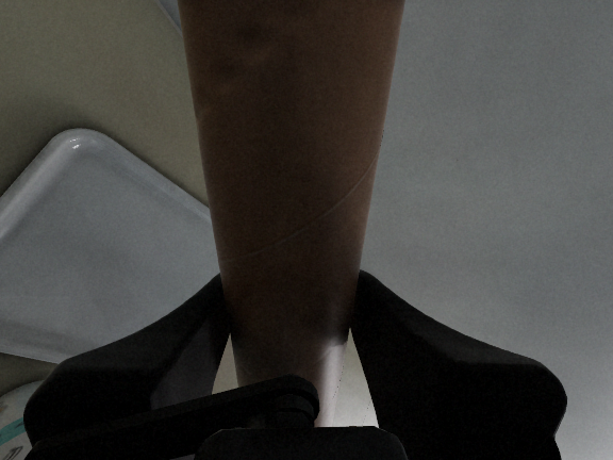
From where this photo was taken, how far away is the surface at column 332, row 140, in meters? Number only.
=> 0.058
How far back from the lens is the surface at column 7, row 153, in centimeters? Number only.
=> 21.6
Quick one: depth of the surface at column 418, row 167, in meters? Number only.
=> 0.332
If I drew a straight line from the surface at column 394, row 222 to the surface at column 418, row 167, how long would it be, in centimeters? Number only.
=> 11.2
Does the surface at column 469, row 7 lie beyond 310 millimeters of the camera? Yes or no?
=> No.
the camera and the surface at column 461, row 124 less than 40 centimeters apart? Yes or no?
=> Yes.
